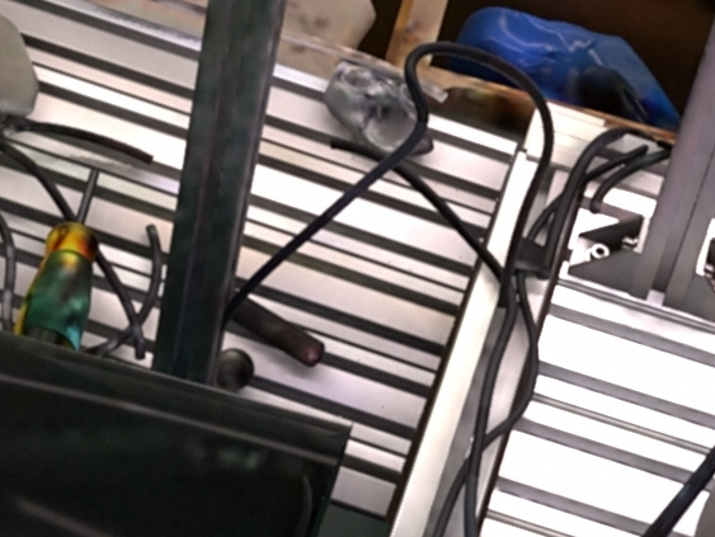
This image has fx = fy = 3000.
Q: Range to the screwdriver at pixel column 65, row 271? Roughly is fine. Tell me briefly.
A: Looks like 5 ft.
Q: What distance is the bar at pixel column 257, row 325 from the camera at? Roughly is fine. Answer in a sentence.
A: Its depth is about 5 ft.
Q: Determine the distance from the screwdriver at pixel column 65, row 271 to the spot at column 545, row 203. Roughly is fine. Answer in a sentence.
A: I get 1 ft.
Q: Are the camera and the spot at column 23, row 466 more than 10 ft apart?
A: No.
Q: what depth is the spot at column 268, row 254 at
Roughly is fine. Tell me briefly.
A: About 5 ft from the camera.
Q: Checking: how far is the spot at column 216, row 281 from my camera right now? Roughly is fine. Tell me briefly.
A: Roughly 5 ft.
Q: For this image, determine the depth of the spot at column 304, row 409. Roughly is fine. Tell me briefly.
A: 5 ft from the camera.
